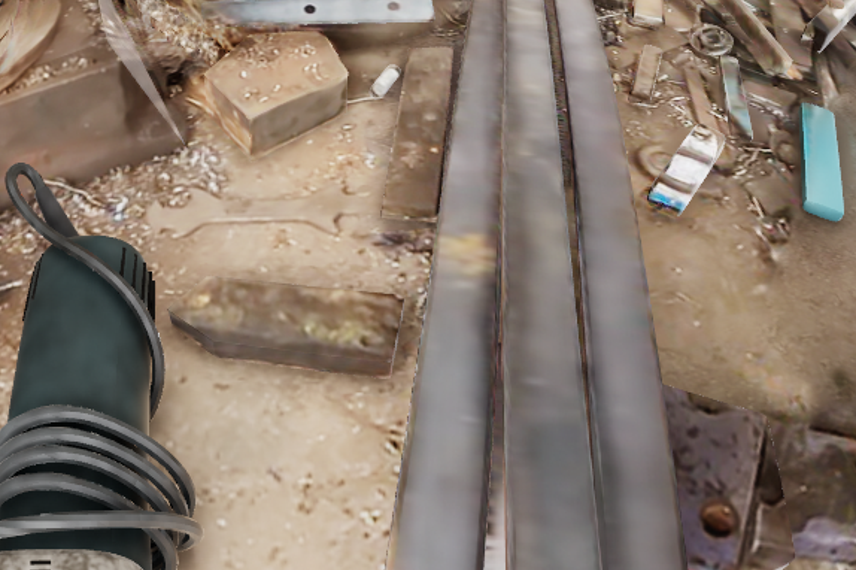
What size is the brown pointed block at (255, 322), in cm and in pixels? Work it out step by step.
Physical size: about 12.0 cm
Edge pixels: (168, 314), (398, 337)
Apparent size = sqrt((398 - 168)^2 + (337 - 314)^2) = 231 px
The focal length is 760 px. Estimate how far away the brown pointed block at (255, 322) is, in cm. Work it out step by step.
Distance = focal length * physical size / apparent size = 760 * 12.0 / 231 = 39.5 cm
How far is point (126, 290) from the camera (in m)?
0.317
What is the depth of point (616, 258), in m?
0.293
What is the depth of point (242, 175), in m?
0.476
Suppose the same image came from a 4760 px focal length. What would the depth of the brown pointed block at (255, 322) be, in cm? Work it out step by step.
Distance = focal length * physical size / apparent size = 4760 * 12.0 / 231 = 247.3 cm
